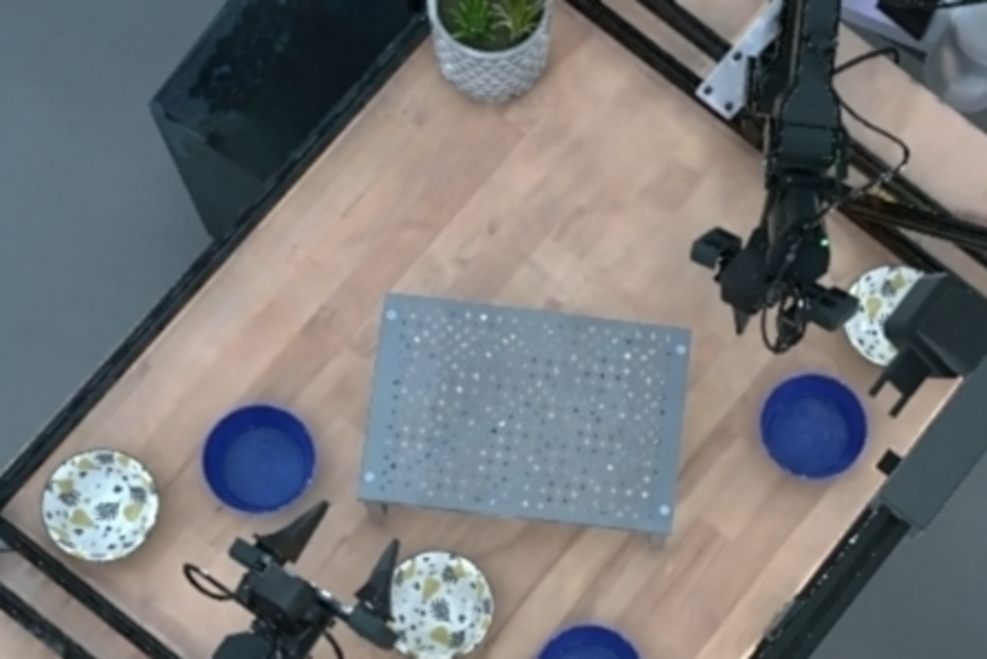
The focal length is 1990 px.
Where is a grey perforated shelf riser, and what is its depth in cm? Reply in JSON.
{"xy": [375, 463], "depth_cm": 200.5}
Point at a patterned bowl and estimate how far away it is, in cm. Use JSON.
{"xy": [122, 516], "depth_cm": 209.5}
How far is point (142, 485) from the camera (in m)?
2.087
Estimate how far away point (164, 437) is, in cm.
212.7
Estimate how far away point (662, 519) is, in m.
2.022
